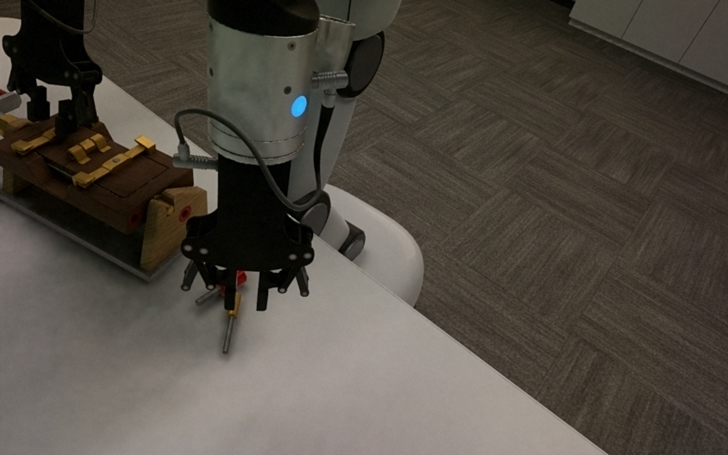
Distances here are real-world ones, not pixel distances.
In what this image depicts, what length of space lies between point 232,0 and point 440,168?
1.851 m

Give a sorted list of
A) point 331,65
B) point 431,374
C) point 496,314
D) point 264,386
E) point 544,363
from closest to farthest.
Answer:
point 331,65
point 264,386
point 431,374
point 544,363
point 496,314

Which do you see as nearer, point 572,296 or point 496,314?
point 496,314

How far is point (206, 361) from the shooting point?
0.436 metres

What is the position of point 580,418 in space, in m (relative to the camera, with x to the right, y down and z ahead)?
(0.575, 0.508, 1.328)

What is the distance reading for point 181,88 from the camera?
2.097 meters

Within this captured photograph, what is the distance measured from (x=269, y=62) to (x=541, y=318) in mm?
1488

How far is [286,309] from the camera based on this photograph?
0.491 metres

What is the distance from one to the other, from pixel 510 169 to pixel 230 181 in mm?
1965

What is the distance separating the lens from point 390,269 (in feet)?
3.933

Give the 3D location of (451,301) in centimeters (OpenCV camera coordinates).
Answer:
(26.8, 22.6, 153.8)

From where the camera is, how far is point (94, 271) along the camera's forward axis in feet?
1.578

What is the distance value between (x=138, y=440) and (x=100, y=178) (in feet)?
0.764

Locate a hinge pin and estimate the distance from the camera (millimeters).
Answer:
(232, 315), 465 millimeters

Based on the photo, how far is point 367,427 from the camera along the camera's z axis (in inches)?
16.58

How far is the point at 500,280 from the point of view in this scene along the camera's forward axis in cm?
164.3

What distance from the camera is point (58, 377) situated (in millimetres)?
402

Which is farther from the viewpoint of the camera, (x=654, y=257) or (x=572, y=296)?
(x=654, y=257)
